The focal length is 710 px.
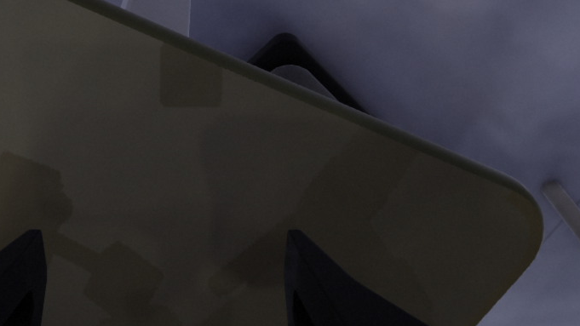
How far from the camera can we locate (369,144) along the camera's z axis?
0.927 ft

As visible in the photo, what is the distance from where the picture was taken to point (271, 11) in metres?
1.03

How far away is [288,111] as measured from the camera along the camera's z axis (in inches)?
10.70

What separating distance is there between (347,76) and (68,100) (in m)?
0.85

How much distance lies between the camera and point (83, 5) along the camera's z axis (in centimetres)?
24.2

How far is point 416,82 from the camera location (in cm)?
111.0

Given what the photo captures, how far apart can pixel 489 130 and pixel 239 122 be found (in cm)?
95.3

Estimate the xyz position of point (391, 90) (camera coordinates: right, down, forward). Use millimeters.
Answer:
(151, -110, 1112)

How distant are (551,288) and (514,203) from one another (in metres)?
1.13

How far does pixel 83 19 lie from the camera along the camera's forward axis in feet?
0.80

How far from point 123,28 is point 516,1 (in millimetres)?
915

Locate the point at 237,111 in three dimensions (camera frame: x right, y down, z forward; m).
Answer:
(-0.020, -0.020, 0.269)

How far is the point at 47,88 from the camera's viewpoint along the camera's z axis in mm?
256

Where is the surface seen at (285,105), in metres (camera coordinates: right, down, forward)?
(-0.002, -0.022, 0.270)

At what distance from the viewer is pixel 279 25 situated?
1038 mm

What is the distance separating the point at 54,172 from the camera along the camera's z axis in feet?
0.90

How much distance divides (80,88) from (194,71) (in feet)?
0.14
